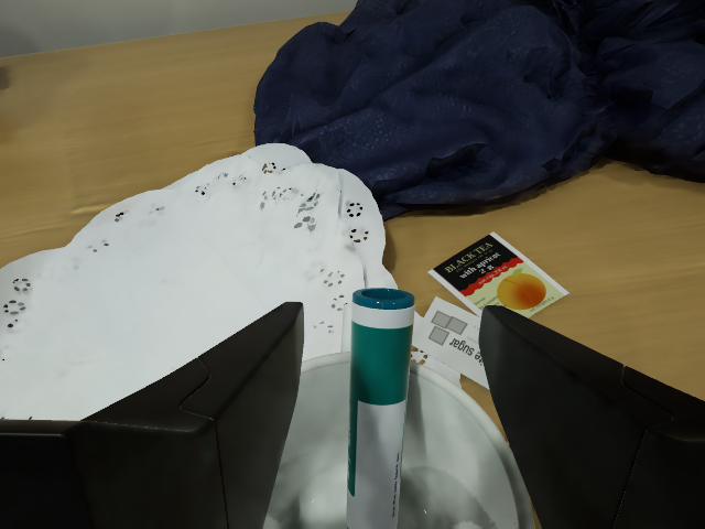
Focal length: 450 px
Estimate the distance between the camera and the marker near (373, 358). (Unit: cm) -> around 13.1 centimeters
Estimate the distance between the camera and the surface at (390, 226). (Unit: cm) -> around 32.3 centimeters
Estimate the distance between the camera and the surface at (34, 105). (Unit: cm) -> around 50.0 centimeters
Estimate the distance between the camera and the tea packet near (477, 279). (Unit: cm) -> around 28.0 centimeters
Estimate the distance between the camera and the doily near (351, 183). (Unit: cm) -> around 29.2 centimeters
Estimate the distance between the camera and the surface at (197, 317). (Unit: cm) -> around 27.1 centimeters
